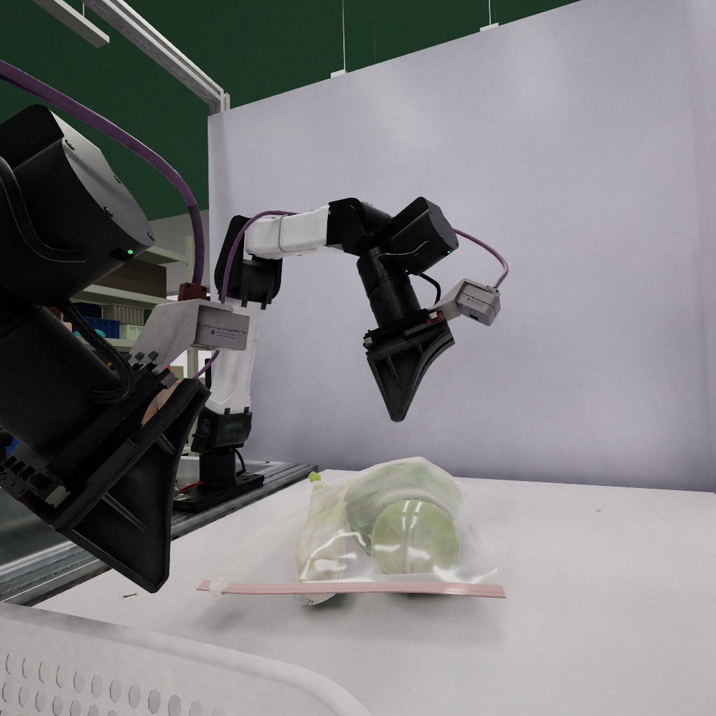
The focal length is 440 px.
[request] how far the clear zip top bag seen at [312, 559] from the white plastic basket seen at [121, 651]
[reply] Around 20.1 cm.
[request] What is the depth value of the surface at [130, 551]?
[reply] Around 24.9 cm.
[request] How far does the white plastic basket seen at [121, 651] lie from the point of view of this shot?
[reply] Around 20.8 cm.
